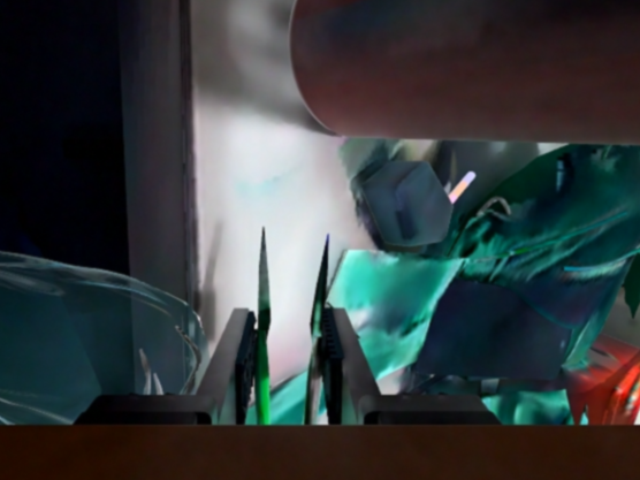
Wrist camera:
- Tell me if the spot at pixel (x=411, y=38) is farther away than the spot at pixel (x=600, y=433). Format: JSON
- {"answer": true}
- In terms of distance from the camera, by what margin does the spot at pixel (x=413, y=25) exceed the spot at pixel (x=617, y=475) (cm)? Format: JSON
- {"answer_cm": 6.9}
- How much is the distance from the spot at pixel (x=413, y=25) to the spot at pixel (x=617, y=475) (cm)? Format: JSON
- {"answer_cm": 12.6}
